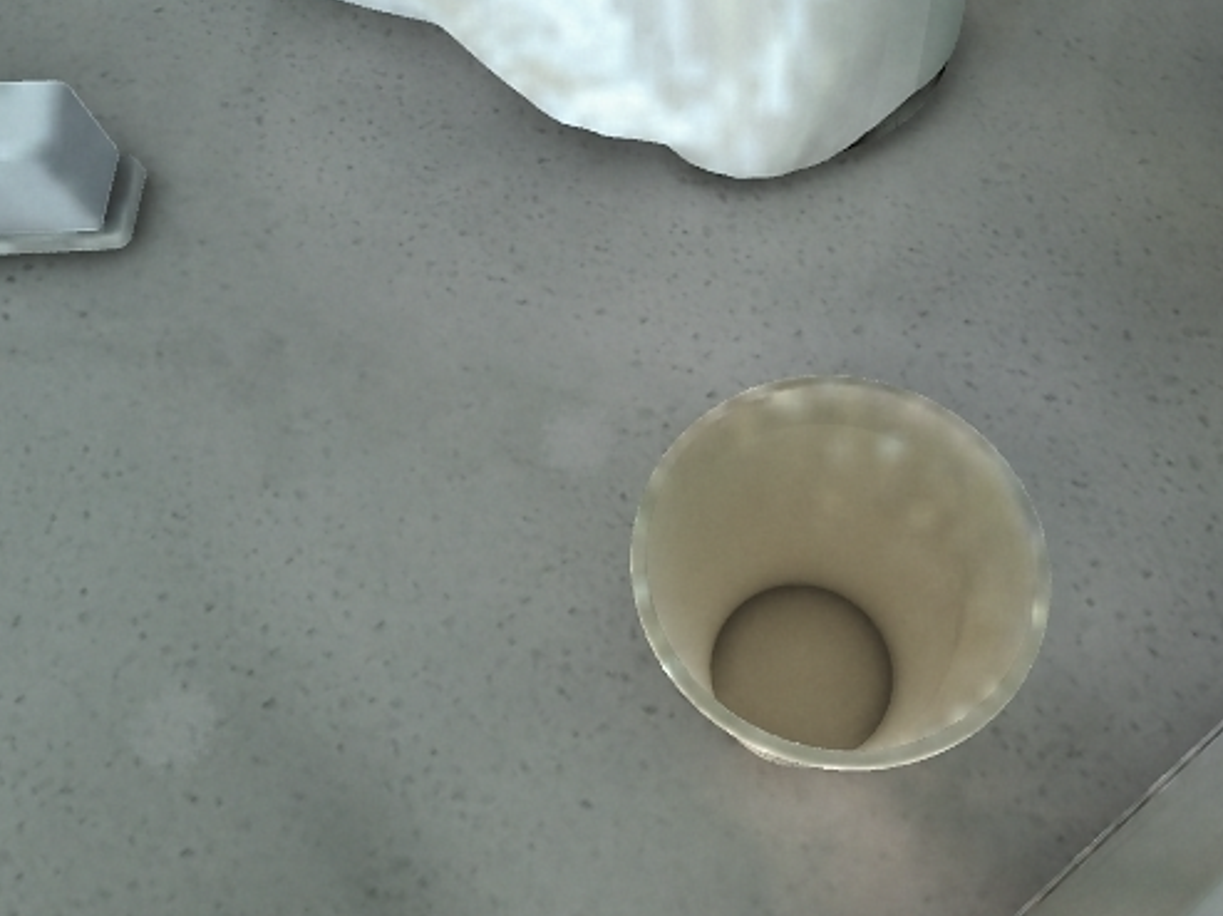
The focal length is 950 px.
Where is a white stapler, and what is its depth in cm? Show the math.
Position in the image: (35, 145)
Opposite edges: (28, 82), (28, 252)
Span in pixels = 252 − 82 = 170 px
True span ≈ 6.2 cm
Distance = focal length × true span / span in pixels = 950 × 6.2 / 170 = 34.6 cm
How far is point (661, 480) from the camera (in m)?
0.209
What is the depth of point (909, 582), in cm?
26.9
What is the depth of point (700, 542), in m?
0.250
